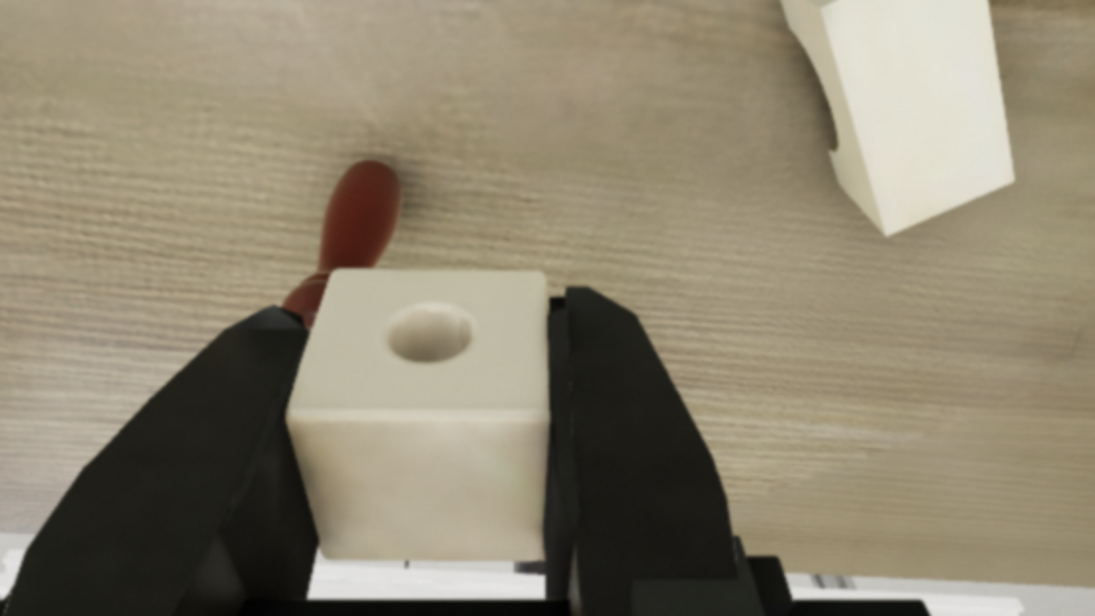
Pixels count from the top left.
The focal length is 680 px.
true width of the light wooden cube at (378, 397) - 2.9cm
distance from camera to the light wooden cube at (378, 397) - 7.6cm
